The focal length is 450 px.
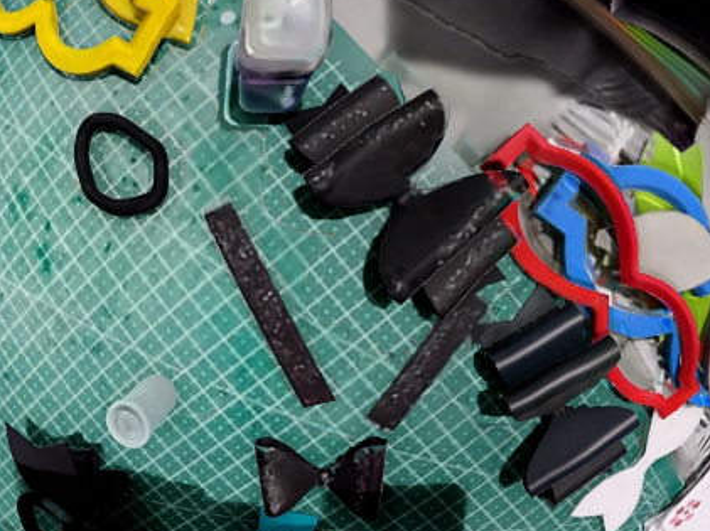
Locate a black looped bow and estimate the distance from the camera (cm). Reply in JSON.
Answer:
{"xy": [555, 370], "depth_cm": 14.3}

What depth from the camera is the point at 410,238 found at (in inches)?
5.49

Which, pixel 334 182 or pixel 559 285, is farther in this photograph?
pixel 559 285

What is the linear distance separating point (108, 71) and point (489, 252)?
6.17 inches

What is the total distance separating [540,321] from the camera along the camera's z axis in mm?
151

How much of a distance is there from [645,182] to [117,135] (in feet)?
0.665

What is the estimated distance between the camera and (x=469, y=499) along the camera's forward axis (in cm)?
16.4

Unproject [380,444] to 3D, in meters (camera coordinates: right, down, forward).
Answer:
(0.010, 0.066, 0.157)

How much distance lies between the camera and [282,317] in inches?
5.98

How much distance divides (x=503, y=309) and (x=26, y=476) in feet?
0.651

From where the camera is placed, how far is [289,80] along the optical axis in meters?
0.122

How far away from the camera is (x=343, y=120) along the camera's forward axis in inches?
5.39

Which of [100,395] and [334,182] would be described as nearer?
[334,182]

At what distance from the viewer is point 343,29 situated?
14.7 centimetres

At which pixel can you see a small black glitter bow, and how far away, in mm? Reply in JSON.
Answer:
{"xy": [295, 476], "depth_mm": 154}

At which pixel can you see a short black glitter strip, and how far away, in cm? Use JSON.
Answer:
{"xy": [449, 332], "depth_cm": 15.5}

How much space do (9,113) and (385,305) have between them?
17.6 centimetres

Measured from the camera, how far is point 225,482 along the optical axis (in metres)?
0.159

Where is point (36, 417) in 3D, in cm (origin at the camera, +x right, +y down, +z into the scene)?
(-13.8, 6.8, 15.4)
